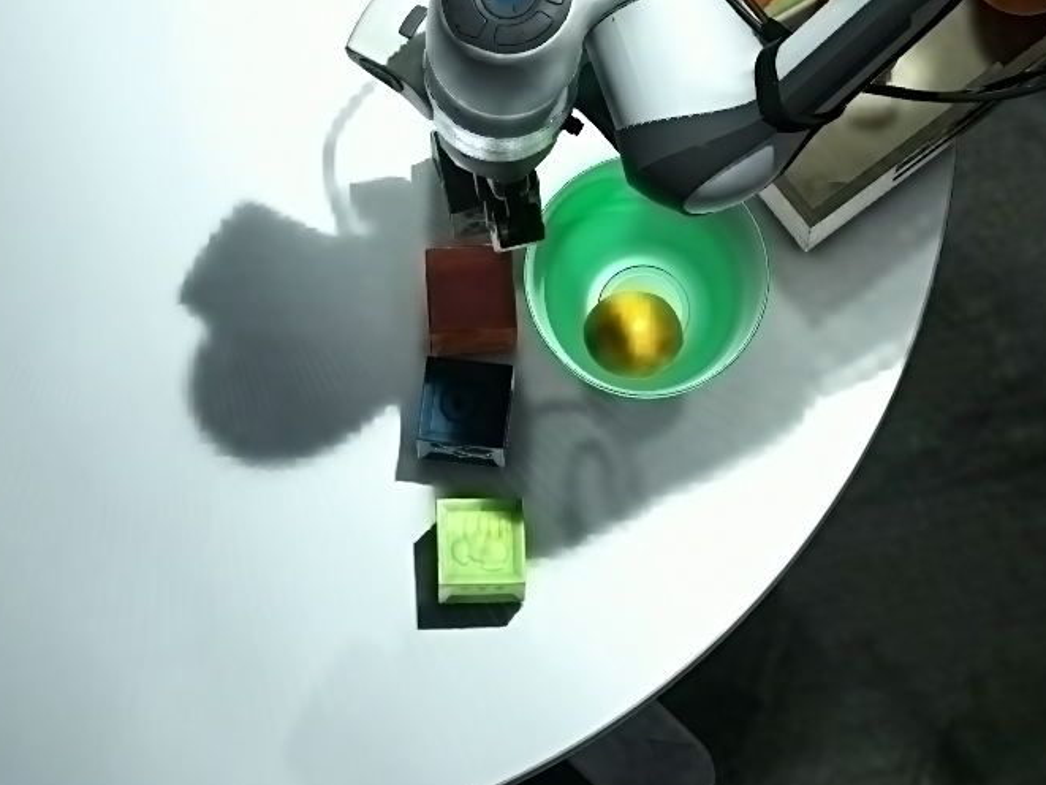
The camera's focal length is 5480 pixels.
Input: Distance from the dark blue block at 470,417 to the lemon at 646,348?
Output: 0.12 m
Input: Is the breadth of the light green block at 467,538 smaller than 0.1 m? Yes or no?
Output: yes
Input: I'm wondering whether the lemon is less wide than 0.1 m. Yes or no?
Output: yes
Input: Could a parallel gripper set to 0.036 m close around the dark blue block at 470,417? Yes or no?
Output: no
